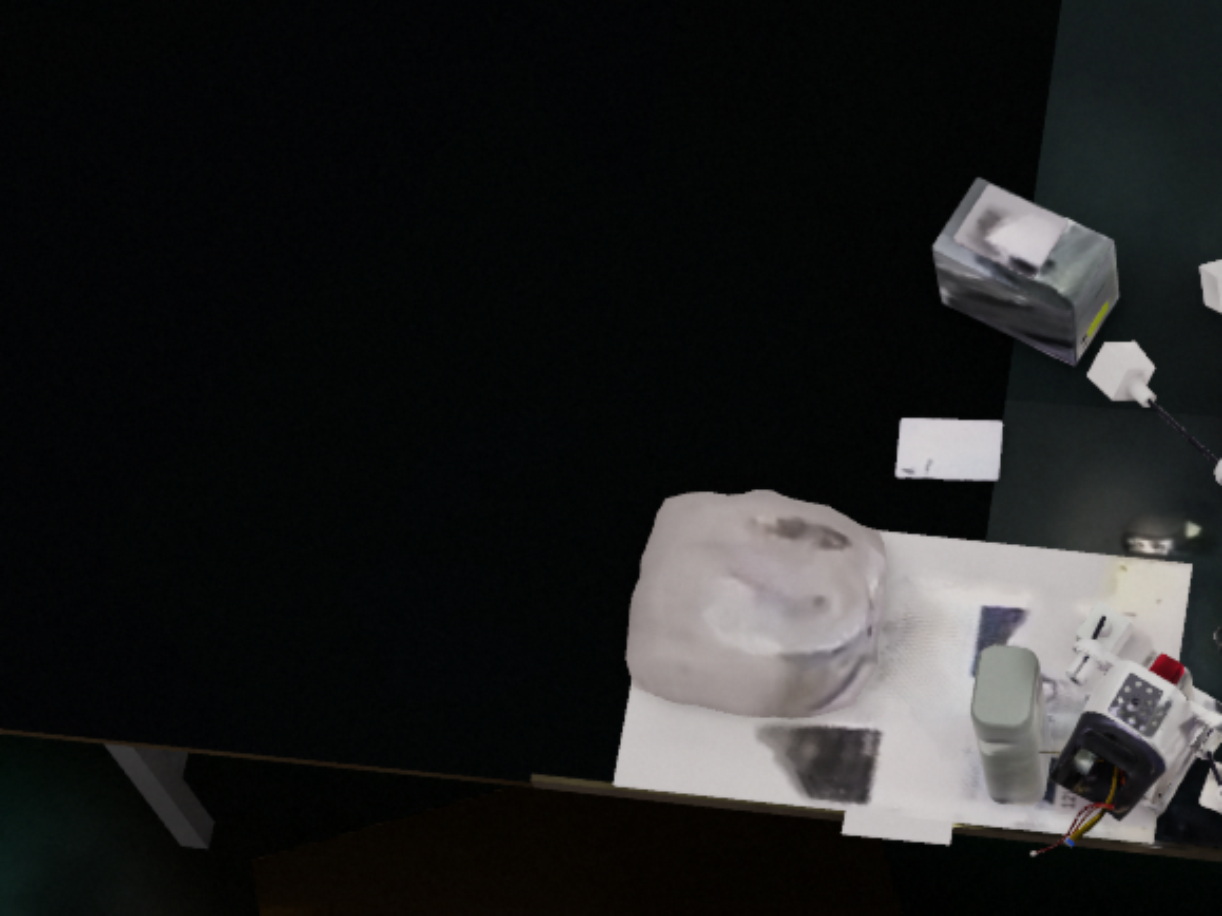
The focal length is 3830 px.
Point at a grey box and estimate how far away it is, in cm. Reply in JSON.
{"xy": [1041, 294], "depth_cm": 459.0}
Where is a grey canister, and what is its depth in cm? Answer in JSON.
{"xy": [1007, 727], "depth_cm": 423.9}
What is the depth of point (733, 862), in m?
5.095
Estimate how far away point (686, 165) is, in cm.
489.8
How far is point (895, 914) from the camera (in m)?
5.036
